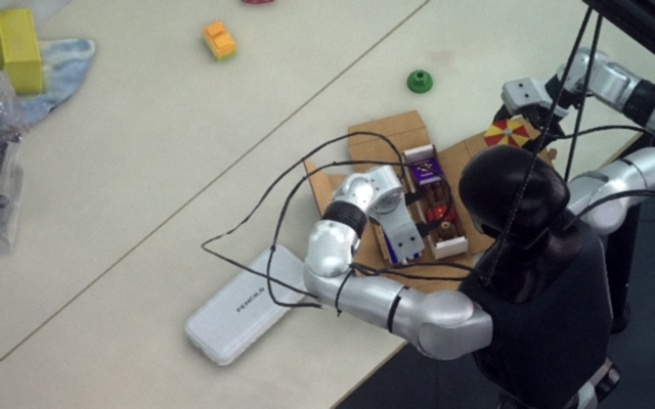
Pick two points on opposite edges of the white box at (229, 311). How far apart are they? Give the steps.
True span ≈ 9.1 cm
Endpoints: (215, 295), (255, 340)
Span in pixels = √((255 − 215)² + (340 − 295)²) = 60 px
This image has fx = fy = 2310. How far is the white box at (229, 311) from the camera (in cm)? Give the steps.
Depth = focal length × true span / span in pixels = 2310 × 9.1 / 60 = 350.4 cm
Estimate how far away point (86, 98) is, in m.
3.666
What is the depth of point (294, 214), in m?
3.544
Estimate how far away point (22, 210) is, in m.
3.566
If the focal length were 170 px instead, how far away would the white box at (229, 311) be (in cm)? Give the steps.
Depth = focal length × true span / span in pixels = 170 × 9.1 / 60 = 25.8 cm
